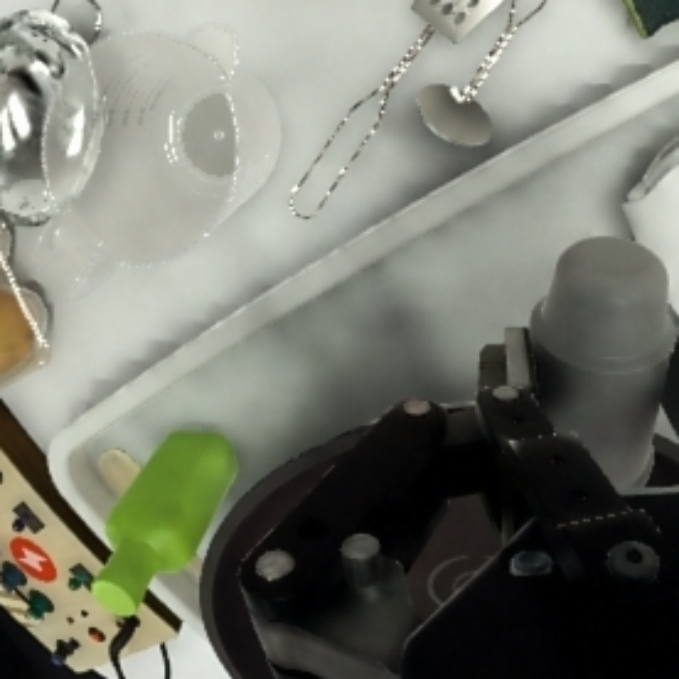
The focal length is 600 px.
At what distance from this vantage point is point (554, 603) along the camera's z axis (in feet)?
0.235

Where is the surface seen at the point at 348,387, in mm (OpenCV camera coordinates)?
(4, 24, 303)

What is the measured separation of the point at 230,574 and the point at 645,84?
31.7 centimetres

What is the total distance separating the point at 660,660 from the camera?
5.9 cm

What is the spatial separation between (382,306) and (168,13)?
0.177 meters

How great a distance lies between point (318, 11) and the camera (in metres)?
0.244

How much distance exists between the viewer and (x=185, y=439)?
12.62 inches

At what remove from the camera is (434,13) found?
0.760 feet

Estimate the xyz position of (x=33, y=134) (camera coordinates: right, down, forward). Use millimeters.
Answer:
(-168, -101, 283)

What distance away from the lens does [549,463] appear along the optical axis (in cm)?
9.0

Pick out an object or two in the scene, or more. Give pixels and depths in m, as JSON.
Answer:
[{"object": "clear measuring jug", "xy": [173, 119], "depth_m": 0.272}]

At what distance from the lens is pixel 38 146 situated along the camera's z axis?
284 mm

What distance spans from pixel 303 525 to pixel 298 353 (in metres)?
0.210

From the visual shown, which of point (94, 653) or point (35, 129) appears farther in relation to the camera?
point (94, 653)

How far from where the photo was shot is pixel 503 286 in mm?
270

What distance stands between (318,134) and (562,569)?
23.0 cm

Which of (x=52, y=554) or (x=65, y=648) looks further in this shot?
(x=65, y=648)
